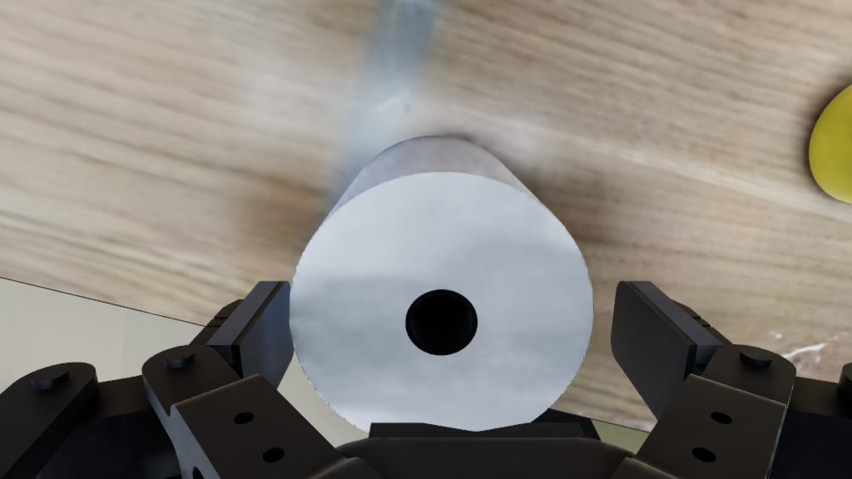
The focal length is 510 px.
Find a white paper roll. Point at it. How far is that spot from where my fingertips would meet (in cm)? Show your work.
Where the fingertips would meet: pixel (452, 305), depth ~ 14.1 cm
White paper roll: pixel (373, 293), depth ~ 11.4 cm
Forward = object depth - fingertip depth = 11.4 - 14.1 = -2.7 cm
Right of the fingertips ~ -1.9 cm
Down from the fingertips ~ -0.6 cm
Distance = sqrt(forward**2 + right**2 + down**2) = sqrt((-2.7)**2 + (-1.9)**2 + (-0.6)**2) = 3.4 cm
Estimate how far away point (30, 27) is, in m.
0.172
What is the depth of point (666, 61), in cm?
17.6
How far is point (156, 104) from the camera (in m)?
0.180
